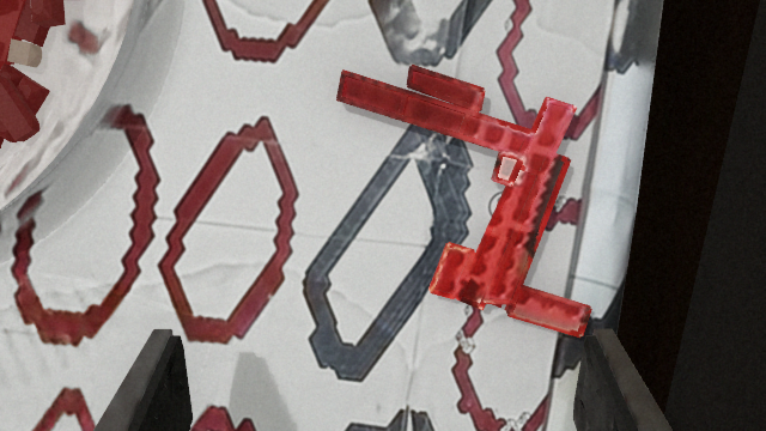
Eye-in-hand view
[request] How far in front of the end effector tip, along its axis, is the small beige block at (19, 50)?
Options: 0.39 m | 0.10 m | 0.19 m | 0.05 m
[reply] 0.05 m
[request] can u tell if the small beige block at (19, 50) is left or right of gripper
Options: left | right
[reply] left
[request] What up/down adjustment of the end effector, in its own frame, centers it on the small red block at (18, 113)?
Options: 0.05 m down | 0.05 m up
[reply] 0.05 m up
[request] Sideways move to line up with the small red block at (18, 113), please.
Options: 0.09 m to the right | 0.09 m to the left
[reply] 0.09 m to the left
